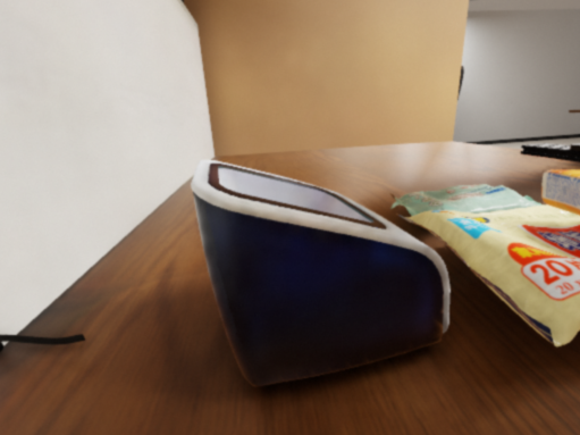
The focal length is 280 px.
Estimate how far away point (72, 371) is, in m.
0.14
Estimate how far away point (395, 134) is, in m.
0.94
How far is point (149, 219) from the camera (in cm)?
34.4
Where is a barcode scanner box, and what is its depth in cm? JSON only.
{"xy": [267, 234], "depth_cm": 9.6}
